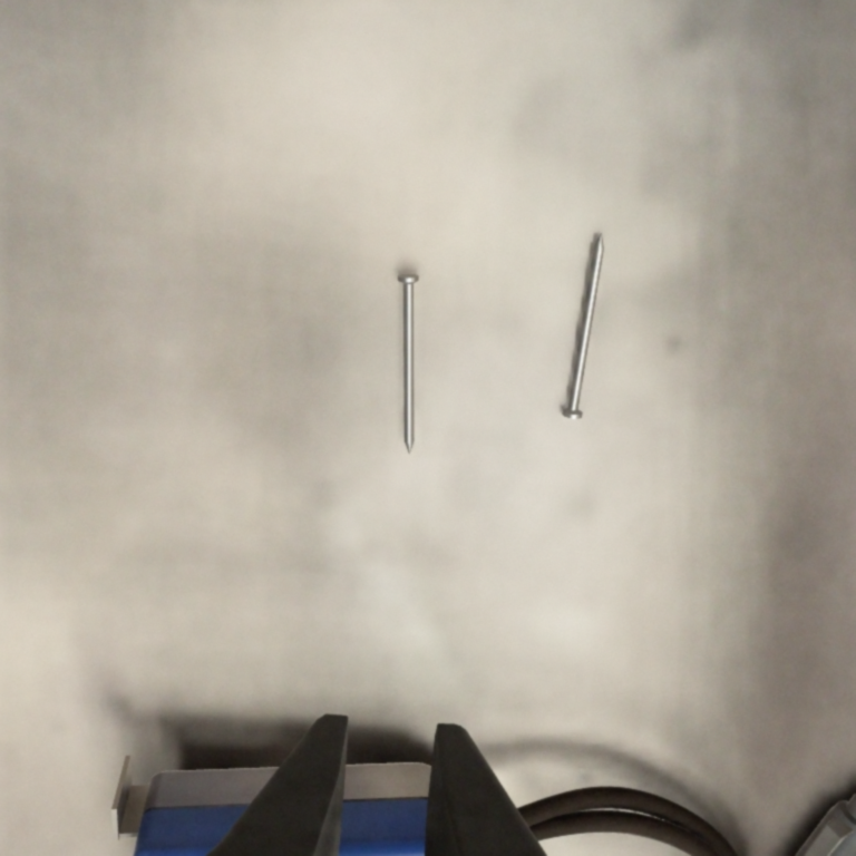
Where does the thin grey rod at pixel (409, 284) sit relative to the end effector, in its frame, along all three axes?
[A] 1 millimeter to the right, 36 millimeters down, 73 millimeters forward
[B] 1 millimeter to the right, 36 millimeters up, 73 millimeters forward

B

With 100 millimeters more along my pointing direction, would I still be short of the surface at (54, 64)?
[A] No
[B] Yes

A

Project the fingertip-to-surface at (12, 572) vector onto the approach axis: how long is it?
[A] 109 millimeters
[B] 163 millimeters
[C] 72 millimeters
[D] 245 millimeters

C

Quick one: in the hand's frame, is the surface at (54, 64) up or down from the tool line, and how far?
[A] 71 millimeters up
[B] 71 millimeters down

A

How much does the wrist need to advance for the fingertips to be even with the surface at (312, 526)?
[A] 73 millimeters
[B] 126 millimeters
[C] 42 millimeters

A

Does the ray from the fingers go within 50 millimeters of the surface at (312, 526)?
[A] No
[B] Yes

B

